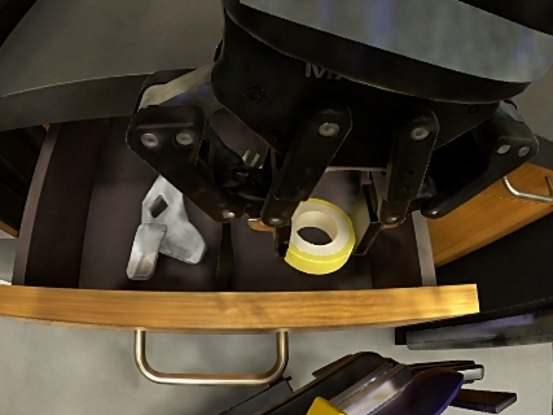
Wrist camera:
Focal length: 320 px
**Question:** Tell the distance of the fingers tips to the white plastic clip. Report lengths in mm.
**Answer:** About 135 millimetres

